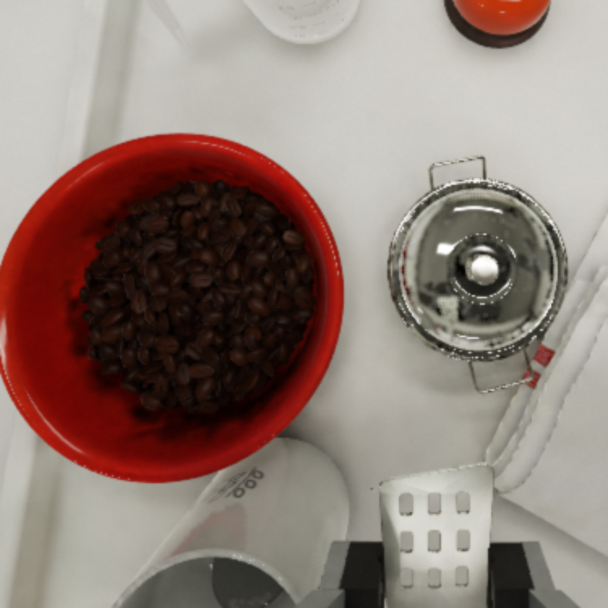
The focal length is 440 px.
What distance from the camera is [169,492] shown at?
0.32 m

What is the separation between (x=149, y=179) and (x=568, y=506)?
285 mm

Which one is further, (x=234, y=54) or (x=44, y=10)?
(x=44, y=10)

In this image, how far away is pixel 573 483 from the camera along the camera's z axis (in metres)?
0.24

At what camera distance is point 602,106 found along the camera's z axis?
22.1 cm

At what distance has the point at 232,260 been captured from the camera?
0.852 ft

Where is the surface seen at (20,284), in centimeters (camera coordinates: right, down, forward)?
(-12.7, -1.8, 26.3)

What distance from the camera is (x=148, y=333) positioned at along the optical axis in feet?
0.90

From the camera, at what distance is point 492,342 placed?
0.22 m

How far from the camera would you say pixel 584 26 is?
215mm

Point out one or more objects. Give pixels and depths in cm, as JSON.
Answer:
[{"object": "coffee beans", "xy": [261, 362], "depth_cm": 26.5}, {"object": "red bowl", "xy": [124, 440], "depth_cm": 26.8}, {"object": "steel slotted spatula", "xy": [462, 607], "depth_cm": 13.6}]

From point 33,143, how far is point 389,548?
0.31 m

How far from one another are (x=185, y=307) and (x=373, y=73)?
17.3cm

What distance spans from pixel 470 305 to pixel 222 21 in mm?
234

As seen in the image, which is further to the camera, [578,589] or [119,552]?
[119,552]

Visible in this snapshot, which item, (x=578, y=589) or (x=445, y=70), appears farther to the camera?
(x=578, y=589)

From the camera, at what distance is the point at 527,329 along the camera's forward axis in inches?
8.58

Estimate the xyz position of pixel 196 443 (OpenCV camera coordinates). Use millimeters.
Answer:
(-43, 59, 261)
